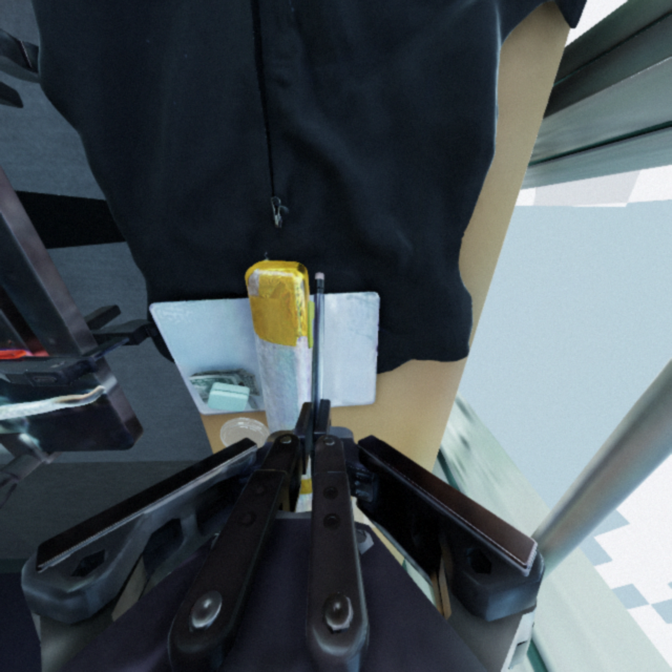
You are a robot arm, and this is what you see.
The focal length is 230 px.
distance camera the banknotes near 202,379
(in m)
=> The distance between the lens and the banknotes near 202,379 is 0.332 m.
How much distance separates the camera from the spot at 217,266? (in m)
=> The z-distance from the camera to the spot at 217,266 is 0.285 m.
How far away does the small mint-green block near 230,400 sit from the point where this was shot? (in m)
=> The estimated depth of the small mint-green block near 230,400 from the camera is 0.337 m.
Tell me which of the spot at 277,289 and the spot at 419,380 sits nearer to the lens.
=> Of the spot at 277,289 and the spot at 419,380, the camera is closer to the spot at 277,289.
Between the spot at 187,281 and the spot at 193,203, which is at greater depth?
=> Between the spot at 187,281 and the spot at 193,203, the more distant from the lens is the spot at 187,281.
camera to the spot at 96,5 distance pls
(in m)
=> From where the picture was taken, the spot at 96,5 is about 0.177 m away.
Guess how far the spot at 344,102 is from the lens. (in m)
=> In camera coordinates, the spot at 344,102 has a depth of 0.221 m.
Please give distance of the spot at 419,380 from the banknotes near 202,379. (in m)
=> Taking depth into account, the spot at 419,380 and the banknotes near 202,379 are 0.345 m apart.
